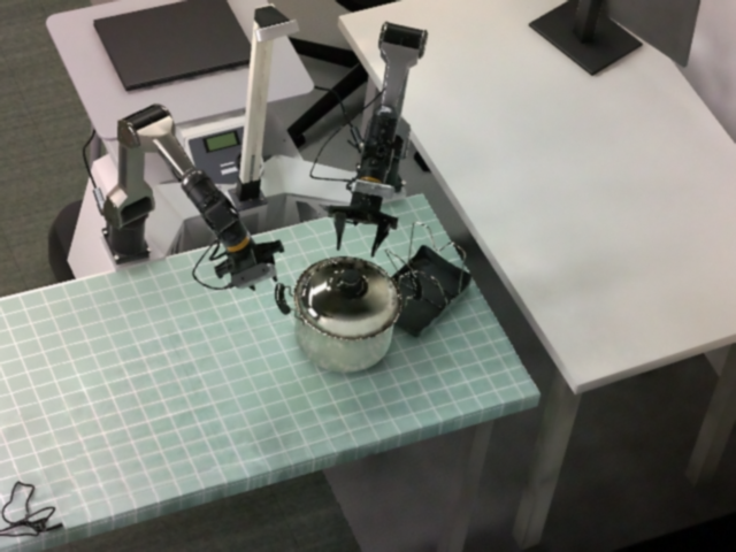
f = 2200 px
The black rack at (432,269) closer than 2 meters to the lens? True or false?
False.
How far is the black cable at (30,523) from me, looking through this camera? In metres, please.
I'd estimate 4.25 meters.
For this image, determine the depth of the laptop at (197,45). In metres, please.
Roughly 5.05 meters.
Work out how far the surface at (144,244) is from the camera's viewpoint. In metres, please.
Roughly 4.70 meters.
